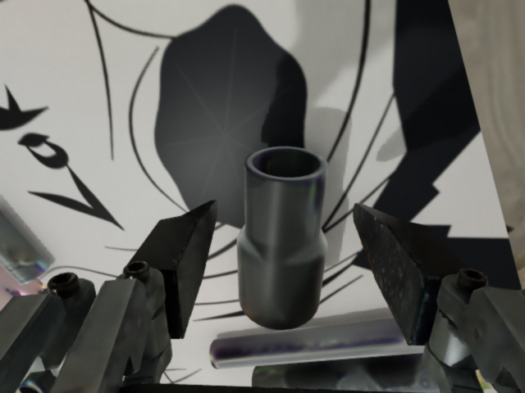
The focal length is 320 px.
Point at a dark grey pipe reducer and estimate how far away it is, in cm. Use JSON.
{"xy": [298, 182], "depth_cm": 11.9}
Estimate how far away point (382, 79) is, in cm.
12.9
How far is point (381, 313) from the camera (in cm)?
19.4
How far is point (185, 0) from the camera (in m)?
0.13
